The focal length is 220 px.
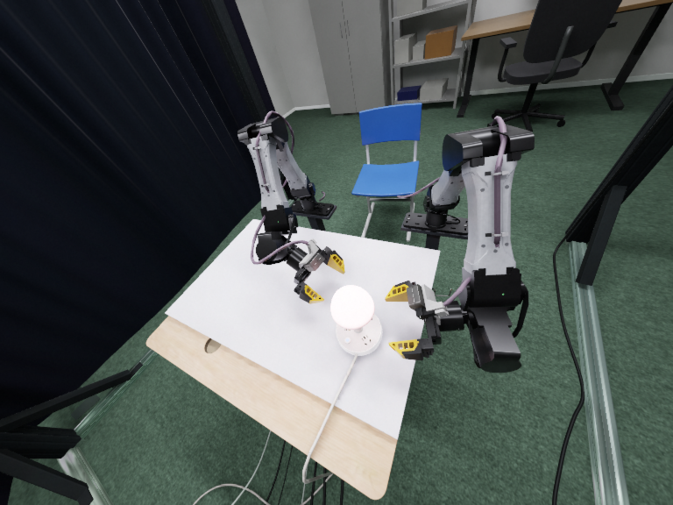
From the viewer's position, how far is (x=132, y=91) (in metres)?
1.335

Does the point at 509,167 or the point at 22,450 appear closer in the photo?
the point at 509,167

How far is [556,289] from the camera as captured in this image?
1132mm

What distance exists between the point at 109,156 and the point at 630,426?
264.6 cm

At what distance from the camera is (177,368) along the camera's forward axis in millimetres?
1301

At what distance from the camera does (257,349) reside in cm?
61.0

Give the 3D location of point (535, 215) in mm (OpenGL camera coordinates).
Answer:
(1315, 246, -1478)

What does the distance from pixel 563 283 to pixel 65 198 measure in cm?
257.9

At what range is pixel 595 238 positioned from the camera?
3.386ft

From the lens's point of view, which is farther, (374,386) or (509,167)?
(374,386)

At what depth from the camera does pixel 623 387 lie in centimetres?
85.5

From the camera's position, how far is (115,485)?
0.994m

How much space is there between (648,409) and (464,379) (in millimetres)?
586

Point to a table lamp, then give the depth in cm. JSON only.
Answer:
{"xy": [345, 305], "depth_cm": 42.2}

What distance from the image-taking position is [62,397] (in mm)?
1059

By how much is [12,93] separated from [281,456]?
76.31 inches

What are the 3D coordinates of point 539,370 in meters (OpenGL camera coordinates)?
(0.853, -0.496, -0.942)

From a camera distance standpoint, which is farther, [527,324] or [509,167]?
[527,324]
